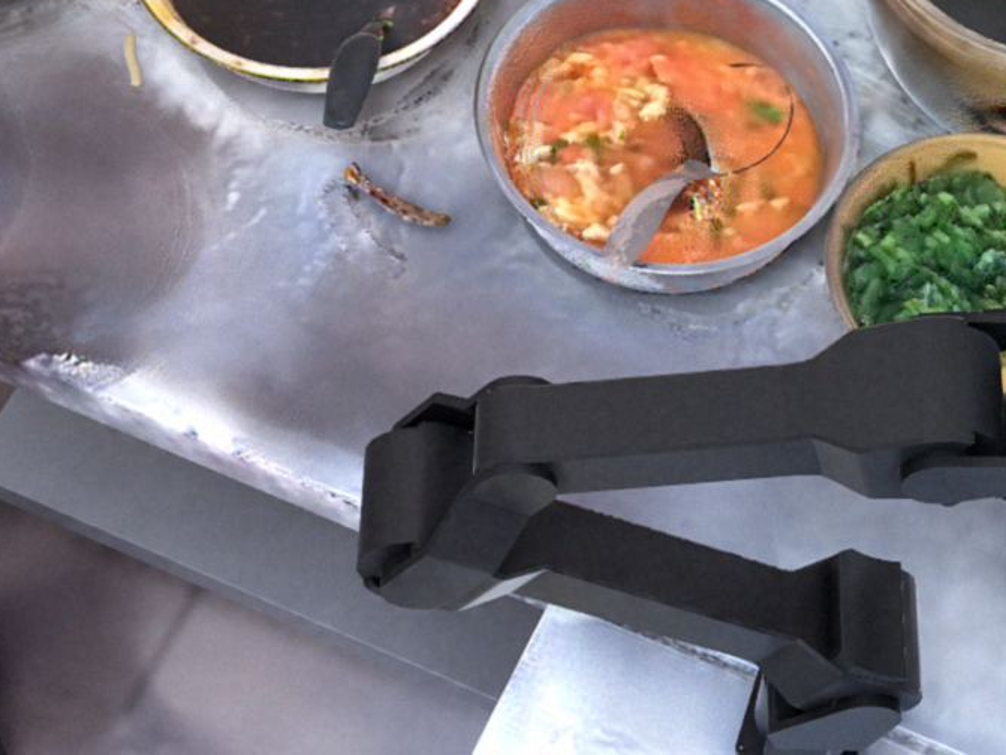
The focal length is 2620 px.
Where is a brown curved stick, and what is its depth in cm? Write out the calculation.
Position in the image: (392, 207)
Edges: (344, 171), (438, 224)
Span in pixels = √((438 − 344)² + (224 − 171)²) = 108 px
Real span ≈ 6.8 cm
Depth = focal length × real span ÷ span in pixels = 2620 × 6.8 ÷ 108 = 165.0 cm
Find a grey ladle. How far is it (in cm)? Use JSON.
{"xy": [653, 208], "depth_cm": 153.7}
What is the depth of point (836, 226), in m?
1.54
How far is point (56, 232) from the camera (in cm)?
158.1
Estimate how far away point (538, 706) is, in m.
1.45
